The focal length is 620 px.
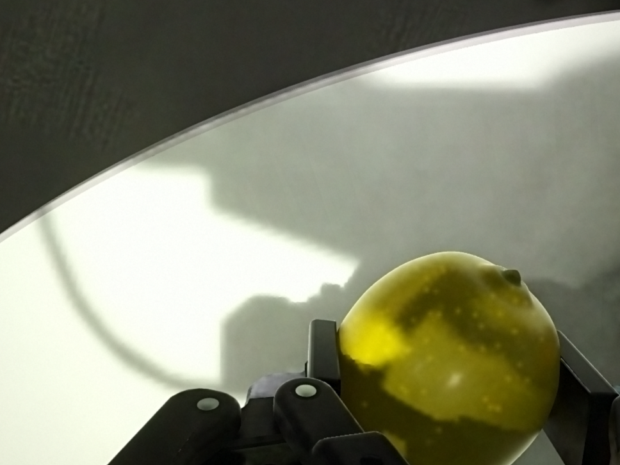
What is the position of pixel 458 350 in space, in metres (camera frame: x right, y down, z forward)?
(0.032, 0.025, 0.131)

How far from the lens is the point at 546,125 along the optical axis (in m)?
0.204

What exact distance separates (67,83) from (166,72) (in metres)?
0.150

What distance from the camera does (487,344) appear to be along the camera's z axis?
13.1cm

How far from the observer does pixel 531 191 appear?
0.210m

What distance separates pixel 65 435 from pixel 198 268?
0.287 ft

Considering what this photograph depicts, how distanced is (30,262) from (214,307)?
67 millimetres

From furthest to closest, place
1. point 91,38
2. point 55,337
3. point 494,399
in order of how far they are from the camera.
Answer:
point 91,38, point 55,337, point 494,399

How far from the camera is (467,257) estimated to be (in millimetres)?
152

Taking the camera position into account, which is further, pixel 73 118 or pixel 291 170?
pixel 73 118

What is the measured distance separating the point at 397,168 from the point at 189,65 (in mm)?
775

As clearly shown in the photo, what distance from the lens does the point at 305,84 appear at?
204mm

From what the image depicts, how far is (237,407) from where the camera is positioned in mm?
115

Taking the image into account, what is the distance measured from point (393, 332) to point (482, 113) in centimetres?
9.7

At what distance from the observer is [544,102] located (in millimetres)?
202

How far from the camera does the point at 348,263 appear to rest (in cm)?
21.8

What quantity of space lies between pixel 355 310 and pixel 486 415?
1.56 inches

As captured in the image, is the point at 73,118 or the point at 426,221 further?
the point at 73,118

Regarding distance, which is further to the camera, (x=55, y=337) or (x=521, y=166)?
(x=55, y=337)

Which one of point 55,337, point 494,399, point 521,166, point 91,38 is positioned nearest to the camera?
point 494,399

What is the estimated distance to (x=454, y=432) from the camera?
13.1 centimetres

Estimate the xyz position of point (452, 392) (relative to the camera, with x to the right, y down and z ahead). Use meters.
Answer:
(0.030, 0.034, 0.130)

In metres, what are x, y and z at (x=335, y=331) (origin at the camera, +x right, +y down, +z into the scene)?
(0.006, 0.025, 0.156)
